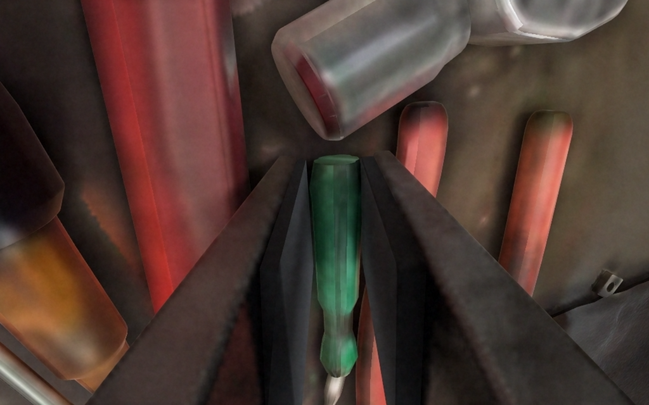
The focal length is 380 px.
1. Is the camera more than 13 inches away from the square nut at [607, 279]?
no
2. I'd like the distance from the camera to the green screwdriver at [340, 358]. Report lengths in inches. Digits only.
4.1
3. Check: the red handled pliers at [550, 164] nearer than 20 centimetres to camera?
yes
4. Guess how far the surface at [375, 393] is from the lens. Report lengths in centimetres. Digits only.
10.9
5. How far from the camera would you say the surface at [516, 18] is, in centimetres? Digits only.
6.9
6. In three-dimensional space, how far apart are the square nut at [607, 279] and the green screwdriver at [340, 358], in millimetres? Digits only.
108
